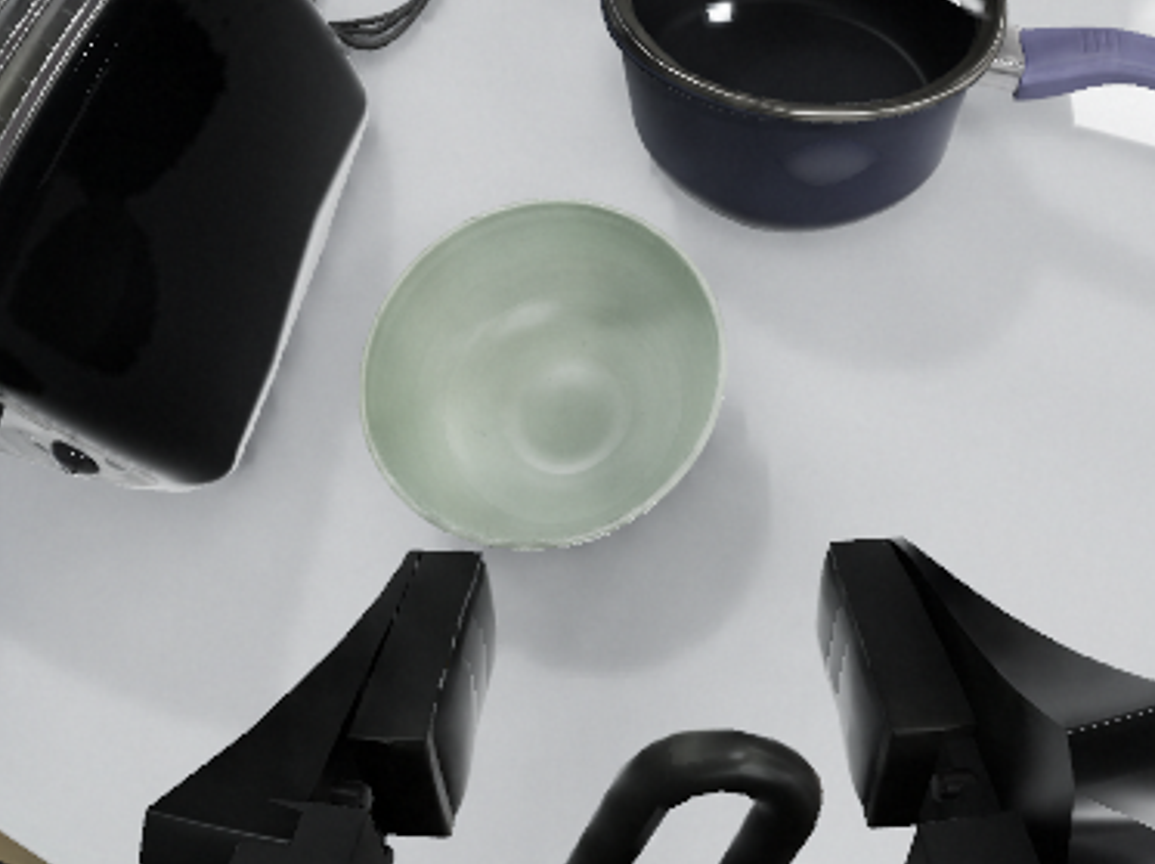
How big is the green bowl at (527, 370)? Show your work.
Physical size ≈ 13.2 cm
Opposite edges: (359, 374), (726, 374)
Apparent size = 726 − 359 = 367 px
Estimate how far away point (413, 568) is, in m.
0.115
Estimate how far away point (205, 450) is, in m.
0.290
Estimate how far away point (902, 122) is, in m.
0.252
